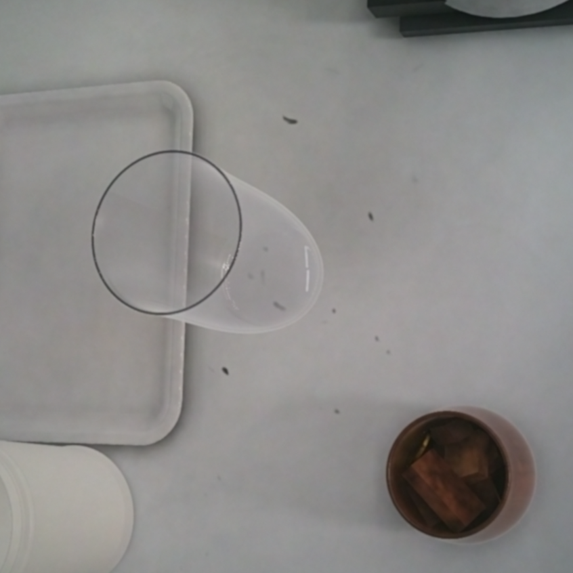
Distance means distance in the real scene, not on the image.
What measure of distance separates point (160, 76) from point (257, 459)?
26.5 centimetres

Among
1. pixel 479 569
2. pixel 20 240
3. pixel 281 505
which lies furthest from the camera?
pixel 20 240

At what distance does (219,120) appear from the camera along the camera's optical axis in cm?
78.4

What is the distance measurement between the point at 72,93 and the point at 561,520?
1.382ft

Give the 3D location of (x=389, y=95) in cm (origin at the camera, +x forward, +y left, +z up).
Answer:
(74.4, -6.4, 11.8)

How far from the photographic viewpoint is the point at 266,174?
0.77 m

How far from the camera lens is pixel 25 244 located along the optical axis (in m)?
0.82

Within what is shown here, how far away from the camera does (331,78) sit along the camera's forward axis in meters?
0.76

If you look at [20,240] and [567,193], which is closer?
[567,193]

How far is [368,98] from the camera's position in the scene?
0.75 meters

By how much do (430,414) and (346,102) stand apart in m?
0.23

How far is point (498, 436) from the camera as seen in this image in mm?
612

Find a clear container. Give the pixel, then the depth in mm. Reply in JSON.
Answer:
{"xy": [188, 229], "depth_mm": 717}

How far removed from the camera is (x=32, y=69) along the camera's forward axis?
2.764ft

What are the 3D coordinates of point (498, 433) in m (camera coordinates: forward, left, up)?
(0.618, -0.109, -0.075)

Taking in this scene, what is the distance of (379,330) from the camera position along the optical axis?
0.72 meters

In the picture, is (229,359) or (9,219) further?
(9,219)

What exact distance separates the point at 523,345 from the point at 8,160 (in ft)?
1.25
